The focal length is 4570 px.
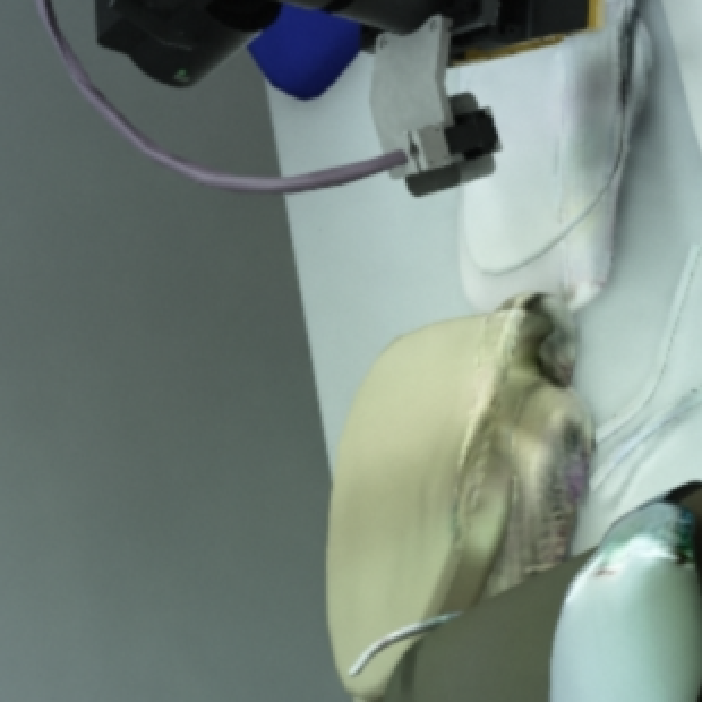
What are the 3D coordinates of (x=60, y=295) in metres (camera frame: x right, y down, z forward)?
(-0.192, -0.037, 3.034)

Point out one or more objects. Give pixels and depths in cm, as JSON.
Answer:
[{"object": "thin white cloth strips", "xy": [694, 399], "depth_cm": 214.1}]

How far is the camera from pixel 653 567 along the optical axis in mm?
1821

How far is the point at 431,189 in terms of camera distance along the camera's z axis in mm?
2155

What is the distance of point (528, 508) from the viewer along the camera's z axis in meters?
2.198

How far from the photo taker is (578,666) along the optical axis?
1.841 meters

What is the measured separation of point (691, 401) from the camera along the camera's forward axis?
2142 millimetres

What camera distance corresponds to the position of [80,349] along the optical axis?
118.83 inches

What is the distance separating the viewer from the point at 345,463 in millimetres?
2317

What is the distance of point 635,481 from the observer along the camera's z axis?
2.174 m
